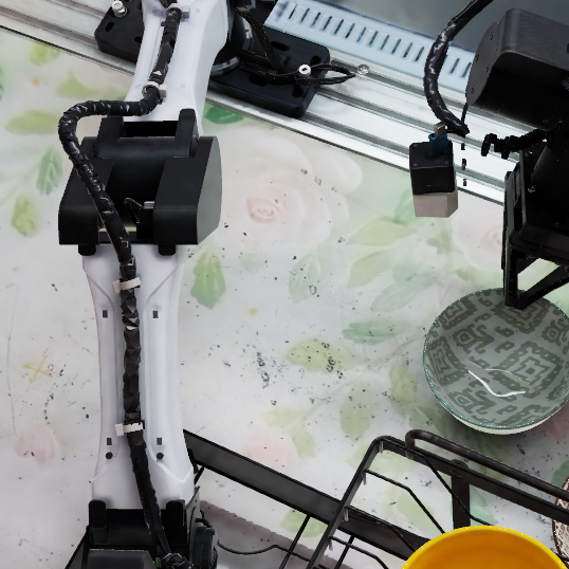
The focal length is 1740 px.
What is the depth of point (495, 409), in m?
1.320
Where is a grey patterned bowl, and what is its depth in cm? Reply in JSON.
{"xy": [530, 359], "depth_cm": 133.6}
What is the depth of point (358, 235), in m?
1.413
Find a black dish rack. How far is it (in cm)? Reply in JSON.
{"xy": [280, 488], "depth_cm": 125.7}
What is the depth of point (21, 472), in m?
1.330
